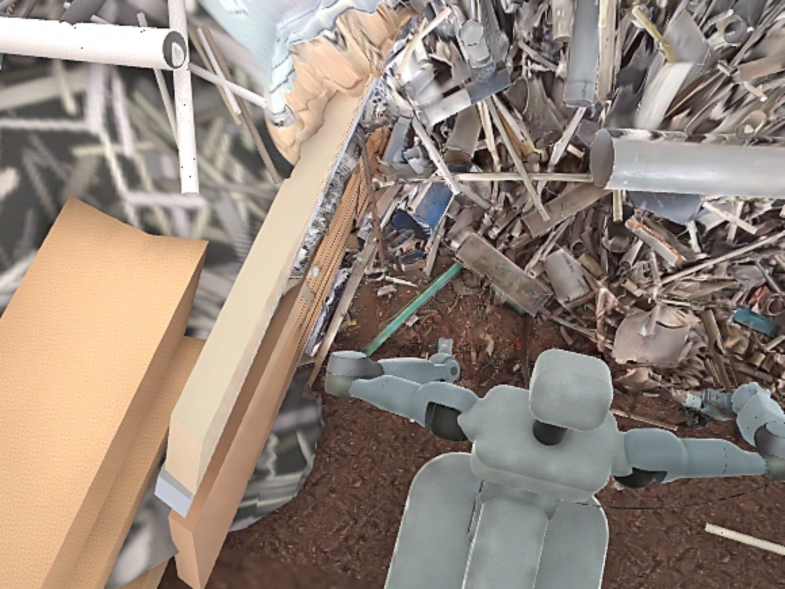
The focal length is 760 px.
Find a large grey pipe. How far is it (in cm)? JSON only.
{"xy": [712, 171], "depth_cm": 223.5}
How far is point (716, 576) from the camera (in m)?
2.32
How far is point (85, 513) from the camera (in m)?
2.15
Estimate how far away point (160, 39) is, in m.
2.15
